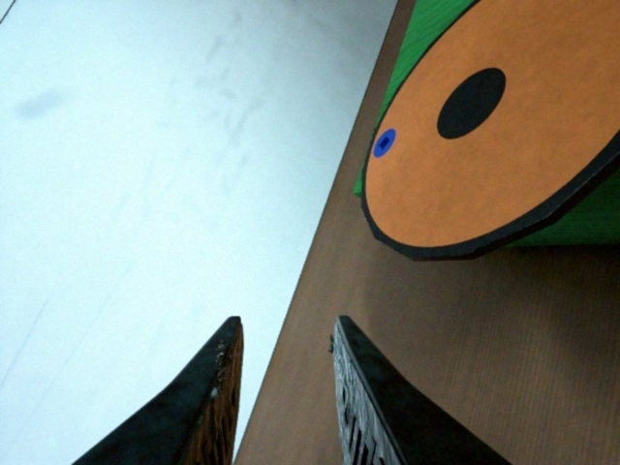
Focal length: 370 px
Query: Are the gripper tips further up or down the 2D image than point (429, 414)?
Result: Up
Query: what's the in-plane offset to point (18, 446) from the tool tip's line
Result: Left: 9.2 in; down: 9.4 in
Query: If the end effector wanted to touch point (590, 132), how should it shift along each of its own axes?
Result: Right: 3.5 in; up: 1.8 in; forward: 1.2 in
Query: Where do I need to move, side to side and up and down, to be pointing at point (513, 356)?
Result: Right: 4.5 in; down: 3.1 in
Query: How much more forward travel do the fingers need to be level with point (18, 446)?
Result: Roughly 4.8 in
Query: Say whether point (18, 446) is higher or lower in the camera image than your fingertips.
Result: Lower
